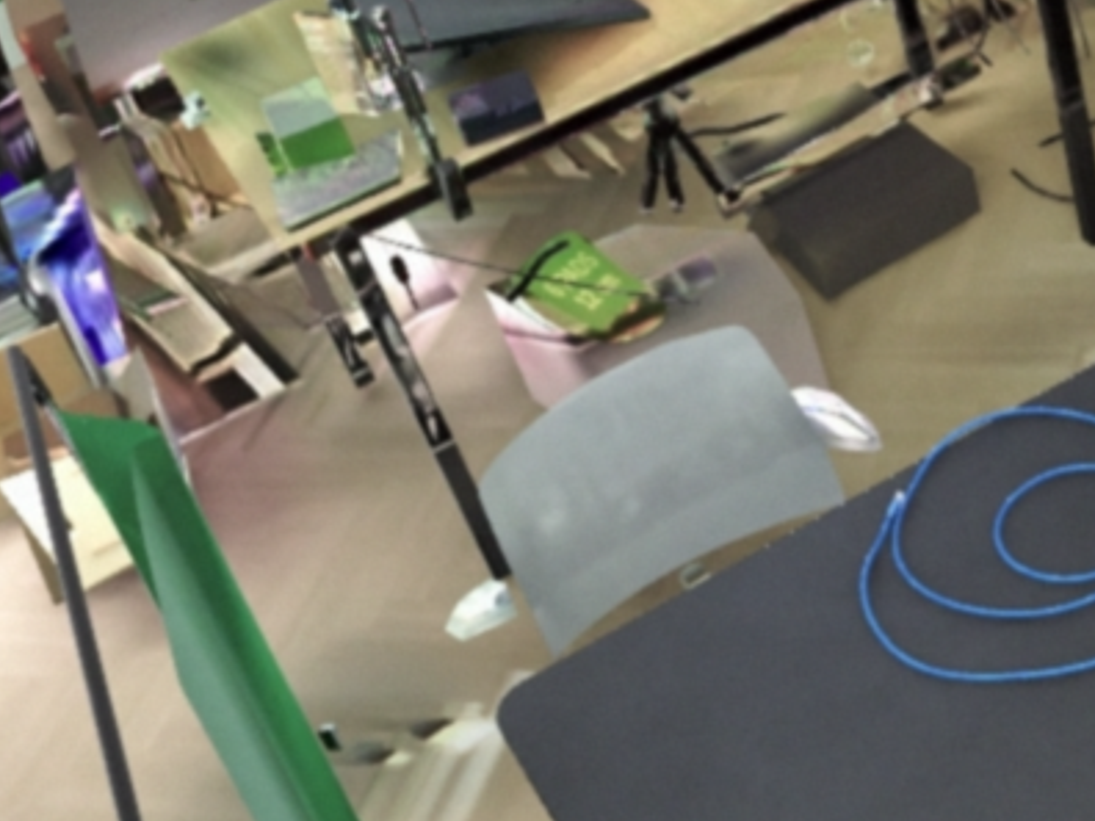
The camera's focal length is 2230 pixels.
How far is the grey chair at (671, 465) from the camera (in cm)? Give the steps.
Physical size ≈ 50.2 cm
Opposite edges: (506, 555), (815, 388)
Size in the image = √((815 - 506)² + (555 - 388)²) = 351 px
Depth = focal length · physical size / size in the image = 2230 · 50.2 / 351 = 318.9 cm
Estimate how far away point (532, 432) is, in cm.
299.2
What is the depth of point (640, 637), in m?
2.753
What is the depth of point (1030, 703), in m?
2.517
